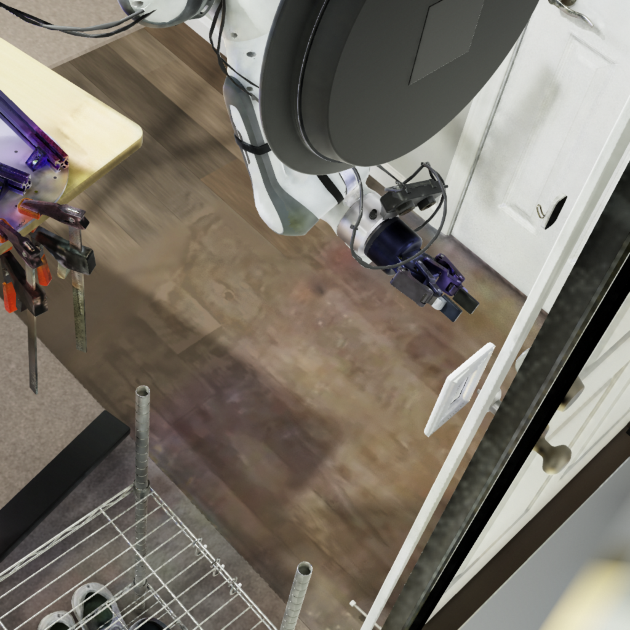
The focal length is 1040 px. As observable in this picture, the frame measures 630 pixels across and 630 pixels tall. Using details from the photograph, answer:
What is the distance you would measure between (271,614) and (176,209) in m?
1.246

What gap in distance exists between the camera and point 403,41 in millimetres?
577

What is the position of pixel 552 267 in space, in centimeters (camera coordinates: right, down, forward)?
(27.0, -5.4, 117.8)

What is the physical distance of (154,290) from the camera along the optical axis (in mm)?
2846

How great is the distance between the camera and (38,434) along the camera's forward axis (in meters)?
2.523

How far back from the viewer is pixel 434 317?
2927 millimetres

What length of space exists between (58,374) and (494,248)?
1282 millimetres

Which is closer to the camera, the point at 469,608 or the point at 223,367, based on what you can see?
the point at 469,608

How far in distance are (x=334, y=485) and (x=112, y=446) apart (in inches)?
21.64

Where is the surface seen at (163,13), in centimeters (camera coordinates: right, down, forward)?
(-17.5, -34.8, 119.5)

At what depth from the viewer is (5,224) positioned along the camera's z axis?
1.485 meters

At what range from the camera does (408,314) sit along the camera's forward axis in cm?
292.1

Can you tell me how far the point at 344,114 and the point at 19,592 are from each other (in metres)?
1.966

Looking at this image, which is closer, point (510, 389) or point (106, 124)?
point (510, 389)

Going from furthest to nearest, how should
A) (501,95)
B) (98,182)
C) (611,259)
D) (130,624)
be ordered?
(98,182)
(501,95)
(130,624)
(611,259)

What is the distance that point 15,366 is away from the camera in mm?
2629

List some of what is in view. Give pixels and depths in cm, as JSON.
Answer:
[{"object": "light switch", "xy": [451, 402], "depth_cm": 126.8}, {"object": "wire shelf rack", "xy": [140, 438], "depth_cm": 169.8}]

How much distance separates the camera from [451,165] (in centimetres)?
293.9
